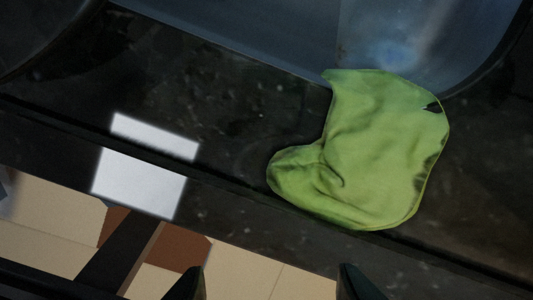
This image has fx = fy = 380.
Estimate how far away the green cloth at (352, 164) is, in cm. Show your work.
Physical span: about 13.5 cm
Edges: (325, 220), (398, 75)
Span in the image = sqrt((398 - 325)^2 + (220 - 75)^2) = 162 px
Distance from the camera = focal length * physical span / span in the image = 380 * 13.5 / 162 = 31.7 cm
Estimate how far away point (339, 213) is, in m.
0.324
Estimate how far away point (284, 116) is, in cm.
30.9
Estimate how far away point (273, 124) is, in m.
0.311
